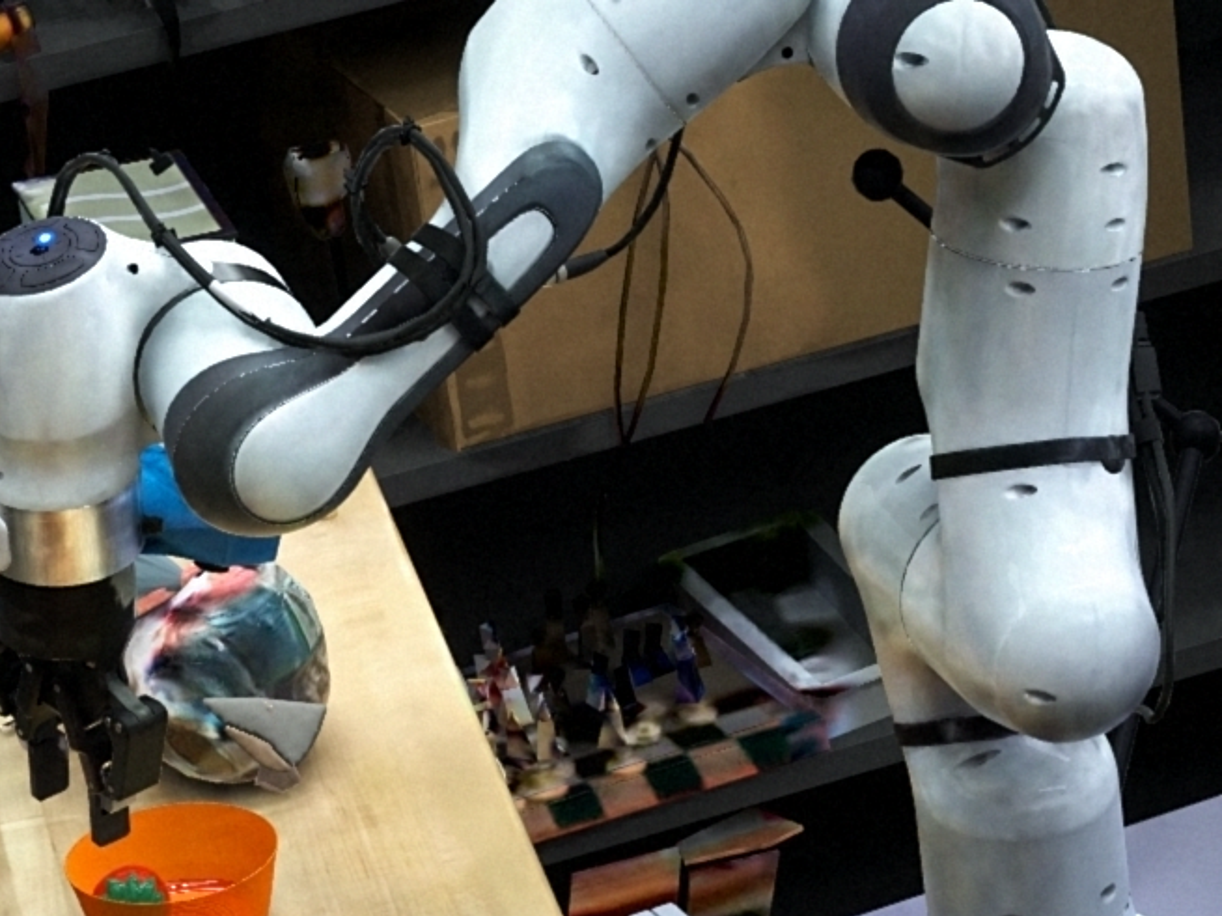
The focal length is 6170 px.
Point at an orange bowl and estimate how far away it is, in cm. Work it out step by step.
Position in the image: (208, 847)
Opposite edges: (71, 886), (272, 886)
Span in pixels = 272 - 71 = 201 px
Actual span ≈ 11.6 cm
Distance = focal length × actual span / span in pixels = 6170 × 11.6 / 201 = 356.1 cm
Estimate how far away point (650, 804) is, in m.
4.793
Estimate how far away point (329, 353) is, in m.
3.043
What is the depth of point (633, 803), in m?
4.787
